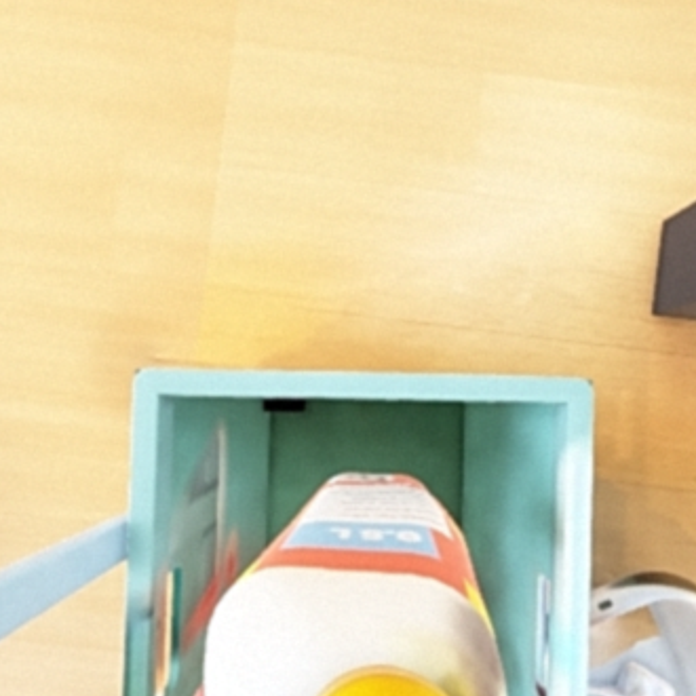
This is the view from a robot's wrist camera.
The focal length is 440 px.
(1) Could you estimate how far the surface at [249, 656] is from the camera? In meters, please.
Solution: Around 0.089 meters
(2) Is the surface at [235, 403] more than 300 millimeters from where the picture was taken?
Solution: Yes
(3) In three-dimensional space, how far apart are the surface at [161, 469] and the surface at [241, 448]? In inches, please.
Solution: Around 8.1 inches
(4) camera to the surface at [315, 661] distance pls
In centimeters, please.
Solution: Around 8.3 centimeters
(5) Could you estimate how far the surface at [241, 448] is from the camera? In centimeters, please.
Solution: Around 48.6 centimeters
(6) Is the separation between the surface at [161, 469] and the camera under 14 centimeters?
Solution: No
